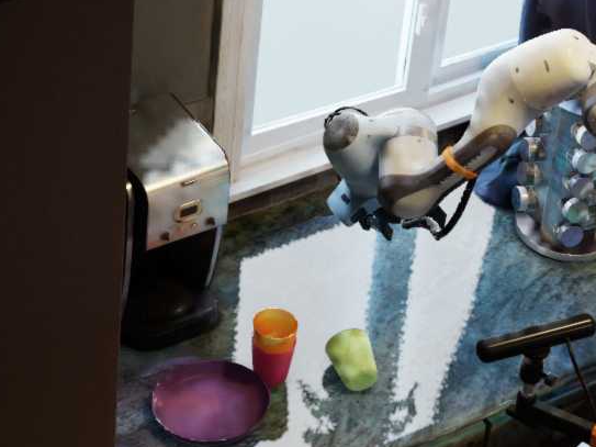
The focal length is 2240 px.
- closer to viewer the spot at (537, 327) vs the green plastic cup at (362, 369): The spot at (537, 327)
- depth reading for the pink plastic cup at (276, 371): 12.2 feet
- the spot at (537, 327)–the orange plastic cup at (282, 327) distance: 2.5 feet
